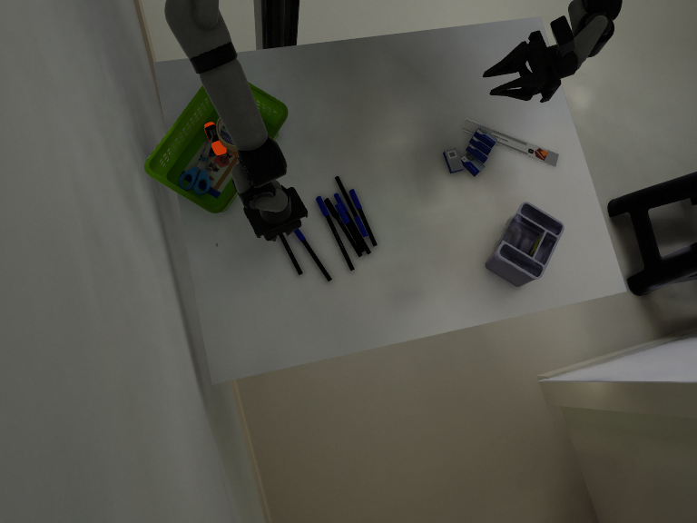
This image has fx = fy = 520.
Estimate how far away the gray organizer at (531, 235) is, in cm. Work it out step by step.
Actual span ~ 16.1 cm
Opposite edges: (507, 281), (543, 211)
Span in pixels = sqrt((543 - 507)**2 + (281 - 211)**2) = 79 px
Depth = focal length * actual span / span in pixels = 520 * 16.1 / 79 = 106.0 cm
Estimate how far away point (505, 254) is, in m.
1.068
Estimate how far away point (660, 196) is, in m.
1.842
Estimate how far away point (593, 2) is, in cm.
86.7
